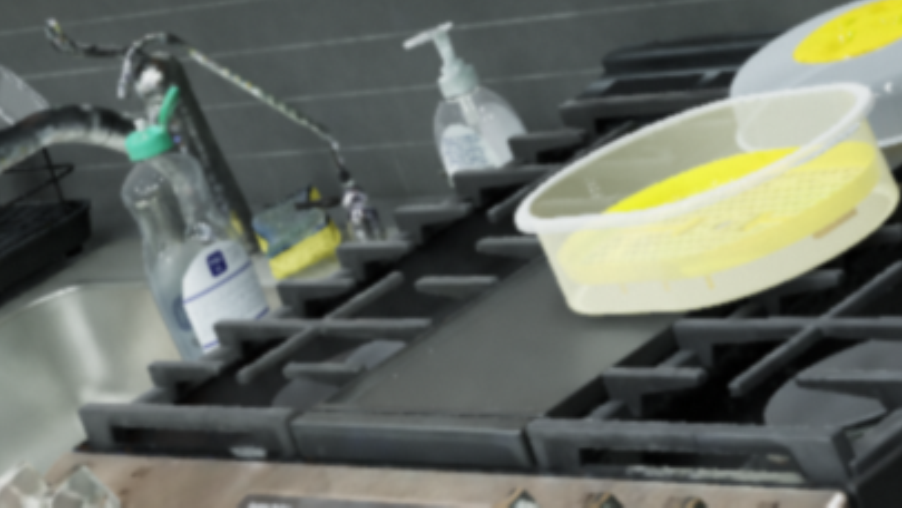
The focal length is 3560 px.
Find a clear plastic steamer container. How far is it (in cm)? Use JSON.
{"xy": [776, 208], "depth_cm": 200.2}
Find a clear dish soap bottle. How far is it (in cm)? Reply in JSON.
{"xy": [197, 243], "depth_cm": 251.1}
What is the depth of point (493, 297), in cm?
224.2
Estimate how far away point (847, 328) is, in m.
1.914
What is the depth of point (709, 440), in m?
1.840
